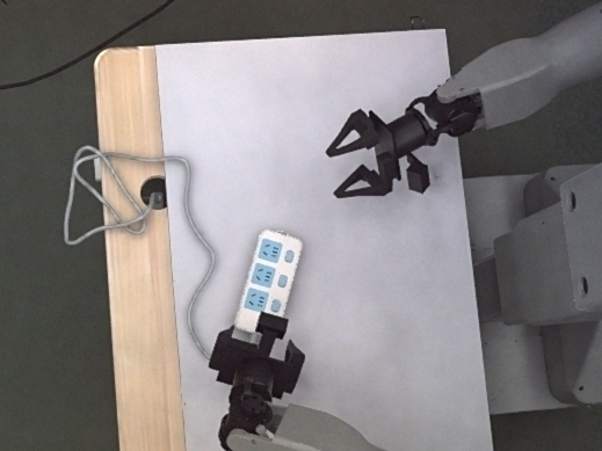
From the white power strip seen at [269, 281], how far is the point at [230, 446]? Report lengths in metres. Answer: 0.35 meters
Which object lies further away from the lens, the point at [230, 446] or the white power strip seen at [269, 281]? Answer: the white power strip seen at [269, 281]
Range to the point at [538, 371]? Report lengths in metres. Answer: 2.17 meters
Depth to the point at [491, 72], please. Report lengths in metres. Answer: 1.60 meters
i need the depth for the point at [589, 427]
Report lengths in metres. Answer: 2.42 meters
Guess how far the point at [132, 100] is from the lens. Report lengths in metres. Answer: 1.73 meters
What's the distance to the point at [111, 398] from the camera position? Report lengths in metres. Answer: 2.27 meters
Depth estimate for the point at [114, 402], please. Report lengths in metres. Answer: 2.27 meters
